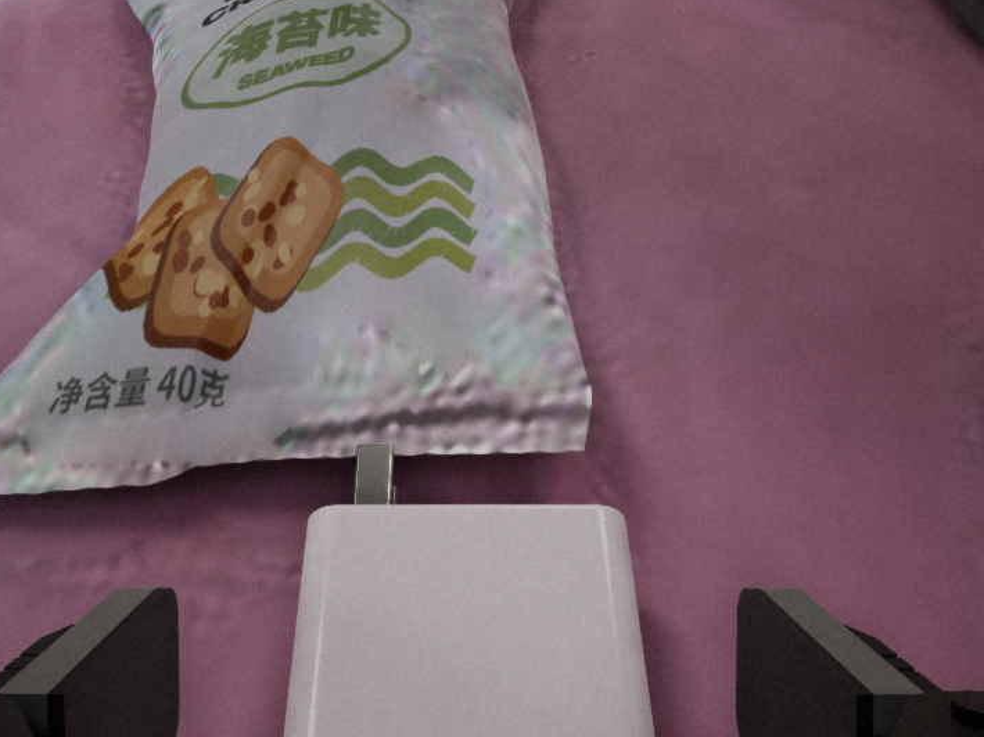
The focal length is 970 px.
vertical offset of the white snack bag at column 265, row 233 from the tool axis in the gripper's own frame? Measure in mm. Shift 61 millimeters up.
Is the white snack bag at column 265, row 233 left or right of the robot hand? Left.
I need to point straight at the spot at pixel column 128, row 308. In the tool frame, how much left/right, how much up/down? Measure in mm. Go 64 millimeters left and 46 millimeters up.
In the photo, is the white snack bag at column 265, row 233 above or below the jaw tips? In the photo, the white snack bag at column 265, row 233 is above the jaw tips.
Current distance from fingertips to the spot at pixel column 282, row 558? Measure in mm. 54 millimeters.
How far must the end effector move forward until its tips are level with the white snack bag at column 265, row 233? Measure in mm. 65 millimeters along the approach axis.
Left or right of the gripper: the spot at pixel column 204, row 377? For the spot at pixel column 204, row 377, it's left.
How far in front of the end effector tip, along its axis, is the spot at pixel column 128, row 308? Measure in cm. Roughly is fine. Around 6 centimeters to go.
